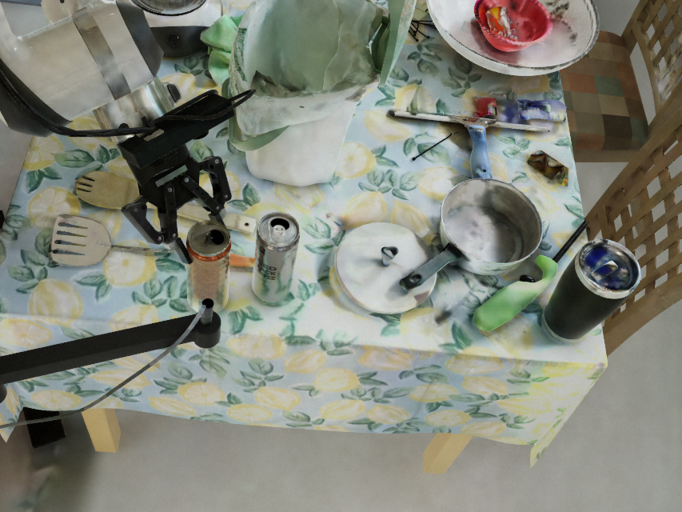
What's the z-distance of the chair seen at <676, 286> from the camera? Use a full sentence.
Measured from the camera, the chair seen at <676, 286> is 1.32 m away.
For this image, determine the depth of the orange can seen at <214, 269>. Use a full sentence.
The depth of the orange can seen at <214, 269> is 1.02 m.
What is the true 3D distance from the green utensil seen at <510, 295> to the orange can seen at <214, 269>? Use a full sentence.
The real-world distance between the green utensil seen at <510, 295> and the orange can seen at <214, 269> is approximately 0.45 m.
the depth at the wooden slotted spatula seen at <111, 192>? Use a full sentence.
The camera depth at the wooden slotted spatula seen at <111, 192> is 1.21 m.
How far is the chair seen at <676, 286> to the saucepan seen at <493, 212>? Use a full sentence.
distance from the chair seen at <676, 286> to the saucepan seen at <493, 212> is roughly 0.33 m
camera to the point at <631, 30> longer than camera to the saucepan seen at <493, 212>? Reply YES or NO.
YES
